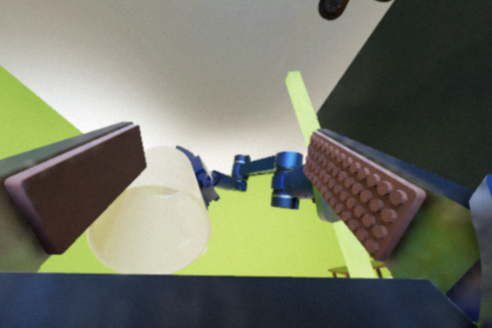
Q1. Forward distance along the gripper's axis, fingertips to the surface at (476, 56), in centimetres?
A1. roughly 6.3 cm

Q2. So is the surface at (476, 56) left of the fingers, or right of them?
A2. right

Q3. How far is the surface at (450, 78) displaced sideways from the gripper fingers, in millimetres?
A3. right 178 mm

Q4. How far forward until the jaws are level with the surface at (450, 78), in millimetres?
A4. roughly 73 mm

